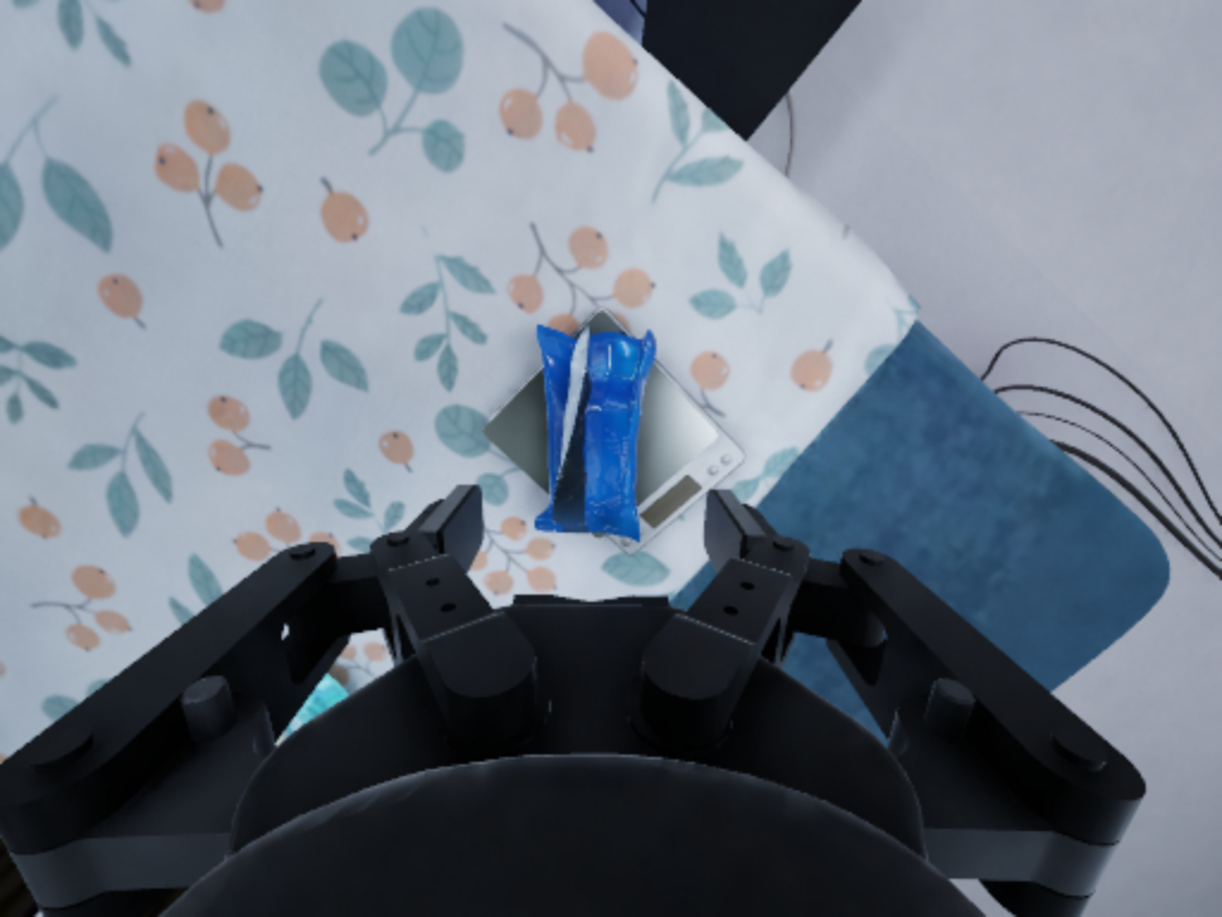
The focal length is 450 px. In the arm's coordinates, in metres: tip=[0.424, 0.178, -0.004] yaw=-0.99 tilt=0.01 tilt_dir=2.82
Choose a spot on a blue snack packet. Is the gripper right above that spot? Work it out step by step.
Blue snack packet: at (595, 433)
Spot straight below the gripper: (597, 443)
Offset right in the picture ≈ -0.001 m
Offset up in the picture ≈ 0.006 m
Picture right, in the arm's axes = (cos(yaw), sin(yaw)) = (cos(-0.99), sin(-0.99)) = (0.549, -0.836)
Picture up, in the arm's axes = (-sin(yaw), cos(yaw)) = (0.836, 0.549)
Move = offset right · picture right + offset up · picture up = -0.001 · (0.549, -0.836) + 0.006 · (0.836, 0.549) = (0.004, 0.004) m
Goal = tip + move = (0.424, 0.178) + (0.004, 0.004) = (0.428, 0.182) m
Length of the move = √(0.004² + 0.004²) = 0.006 m
Lined up (within 0.02 m)? 0.006 < 0.02, so yes
